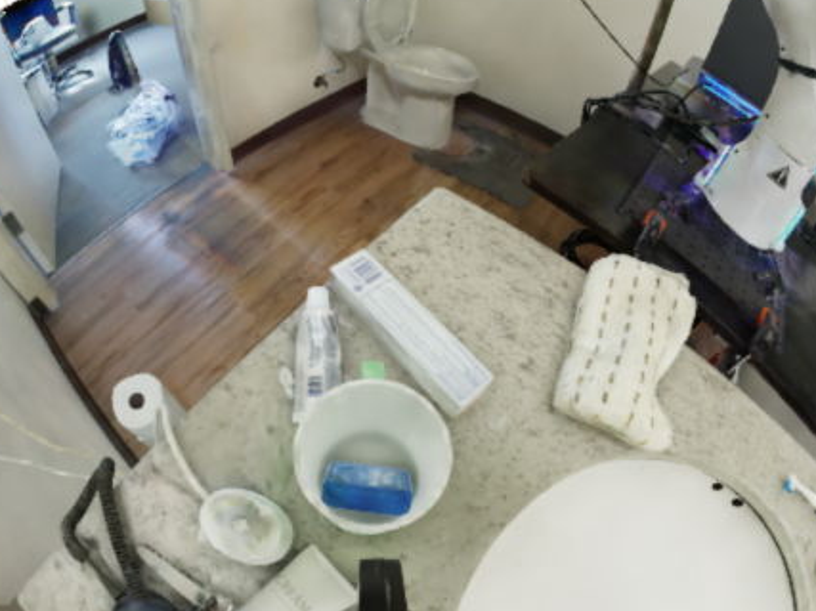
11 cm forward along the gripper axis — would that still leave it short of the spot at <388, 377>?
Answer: yes
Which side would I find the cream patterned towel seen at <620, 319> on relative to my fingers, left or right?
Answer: right
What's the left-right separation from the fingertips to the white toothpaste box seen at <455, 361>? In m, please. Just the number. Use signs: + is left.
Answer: -0.056
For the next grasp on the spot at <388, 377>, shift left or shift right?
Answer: right
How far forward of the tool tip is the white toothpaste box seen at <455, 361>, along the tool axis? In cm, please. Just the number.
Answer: 16.9
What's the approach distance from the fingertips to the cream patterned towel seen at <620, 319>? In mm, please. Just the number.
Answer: 187
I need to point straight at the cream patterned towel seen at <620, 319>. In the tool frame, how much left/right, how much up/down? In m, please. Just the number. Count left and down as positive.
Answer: [-0.201, -0.089]
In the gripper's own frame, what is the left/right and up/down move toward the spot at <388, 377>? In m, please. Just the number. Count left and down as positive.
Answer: [-0.011, -0.047]
